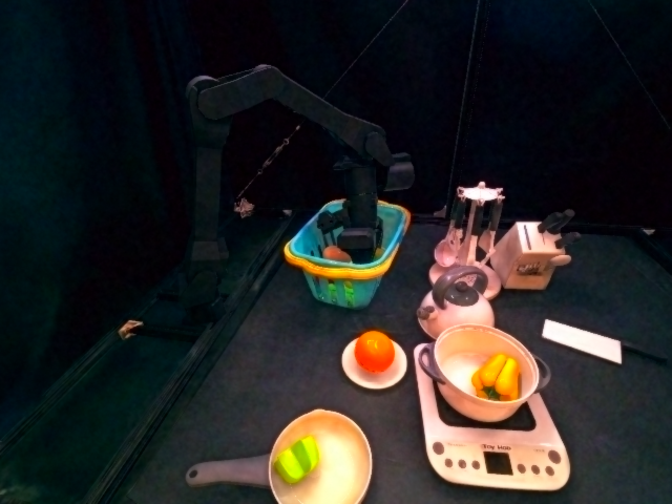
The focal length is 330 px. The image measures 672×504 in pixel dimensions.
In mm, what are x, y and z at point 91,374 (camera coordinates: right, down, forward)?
(-392, 196, 525)

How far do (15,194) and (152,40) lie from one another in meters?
0.363

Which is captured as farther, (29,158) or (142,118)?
(142,118)

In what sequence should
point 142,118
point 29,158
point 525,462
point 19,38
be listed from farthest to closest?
point 142,118 > point 29,158 > point 19,38 > point 525,462

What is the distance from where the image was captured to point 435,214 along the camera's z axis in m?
0.875

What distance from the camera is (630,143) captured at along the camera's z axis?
711 millimetres

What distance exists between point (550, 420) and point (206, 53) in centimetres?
94.1

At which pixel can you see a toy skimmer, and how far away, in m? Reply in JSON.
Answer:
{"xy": [476, 226], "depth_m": 0.564}

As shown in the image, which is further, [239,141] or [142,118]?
[239,141]

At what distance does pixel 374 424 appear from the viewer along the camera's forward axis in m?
0.435

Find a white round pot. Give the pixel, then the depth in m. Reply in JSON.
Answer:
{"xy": [457, 361], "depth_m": 0.469}

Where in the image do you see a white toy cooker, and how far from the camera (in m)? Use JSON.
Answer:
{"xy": [511, 452], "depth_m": 0.371}

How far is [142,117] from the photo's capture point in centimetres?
62.7

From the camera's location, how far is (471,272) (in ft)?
1.675

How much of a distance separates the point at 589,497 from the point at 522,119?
2.254 ft

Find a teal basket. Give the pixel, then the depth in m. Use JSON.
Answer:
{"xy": [396, 227], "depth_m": 0.695}

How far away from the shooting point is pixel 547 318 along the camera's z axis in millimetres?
581

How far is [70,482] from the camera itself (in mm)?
394

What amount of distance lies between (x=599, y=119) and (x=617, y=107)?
3.5cm

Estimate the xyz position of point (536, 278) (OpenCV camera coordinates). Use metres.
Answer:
(0.382, 0.051, 0.626)

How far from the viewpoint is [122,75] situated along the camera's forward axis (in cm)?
58.0
